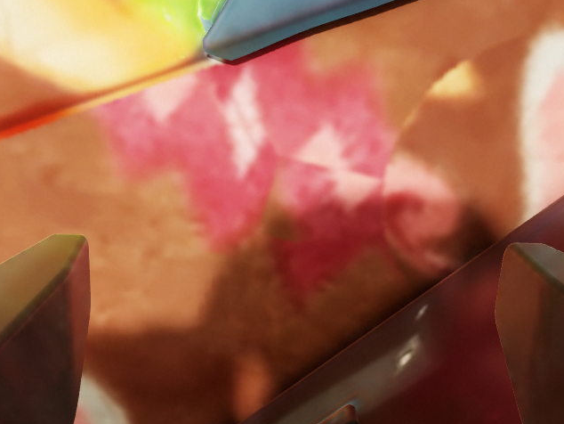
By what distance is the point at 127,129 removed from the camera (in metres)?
0.229

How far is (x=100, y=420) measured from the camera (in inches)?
10.34

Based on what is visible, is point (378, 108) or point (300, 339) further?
point (300, 339)

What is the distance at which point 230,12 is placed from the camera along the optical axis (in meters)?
0.214

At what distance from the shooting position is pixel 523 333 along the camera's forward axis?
10.5cm

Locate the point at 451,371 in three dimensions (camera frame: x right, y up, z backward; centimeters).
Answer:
(3.8, -3.6, -21.6)

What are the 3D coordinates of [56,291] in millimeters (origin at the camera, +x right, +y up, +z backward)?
(-22, -8, -90)

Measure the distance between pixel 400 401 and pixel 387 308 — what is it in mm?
38

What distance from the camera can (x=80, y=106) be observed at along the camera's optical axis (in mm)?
225

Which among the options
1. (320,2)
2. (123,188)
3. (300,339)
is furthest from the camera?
(300,339)

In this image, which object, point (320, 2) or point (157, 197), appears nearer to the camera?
point (320, 2)

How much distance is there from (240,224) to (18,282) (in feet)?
0.501

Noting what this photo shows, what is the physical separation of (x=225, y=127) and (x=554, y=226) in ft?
0.272

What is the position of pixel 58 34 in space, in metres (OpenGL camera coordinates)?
(-0.053, 0.042, -0.218)

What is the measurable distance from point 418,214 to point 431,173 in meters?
0.011

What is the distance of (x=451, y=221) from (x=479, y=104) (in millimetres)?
31

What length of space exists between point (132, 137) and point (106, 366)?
67 mm

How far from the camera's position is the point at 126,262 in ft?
0.798

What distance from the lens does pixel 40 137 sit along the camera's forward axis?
0.228 metres

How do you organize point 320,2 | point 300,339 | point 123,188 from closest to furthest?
point 320,2
point 123,188
point 300,339

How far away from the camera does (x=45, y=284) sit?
3.50 inches

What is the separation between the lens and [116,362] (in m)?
0.255
